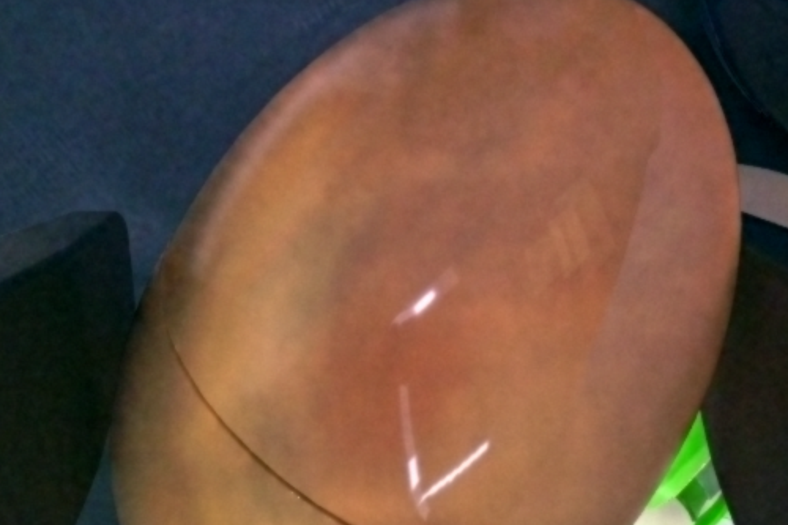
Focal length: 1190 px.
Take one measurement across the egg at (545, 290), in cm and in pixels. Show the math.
Actual size ~ 3.6 cm
Edge pixels: (247, 125), (710, 382)
Size in pixels = sqrt((710 - 247)**2 + (382 - 125)**2) = 530 px
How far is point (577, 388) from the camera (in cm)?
7.3
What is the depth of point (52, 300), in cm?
8.1
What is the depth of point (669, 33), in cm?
8.0
